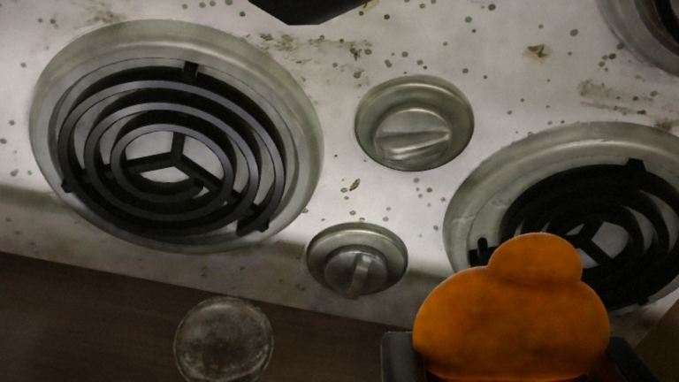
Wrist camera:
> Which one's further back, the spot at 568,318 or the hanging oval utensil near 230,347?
hanging oval utensil near 230,347
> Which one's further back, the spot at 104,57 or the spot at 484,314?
spot at 104,57
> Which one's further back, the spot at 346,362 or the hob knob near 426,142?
spot at 346,362
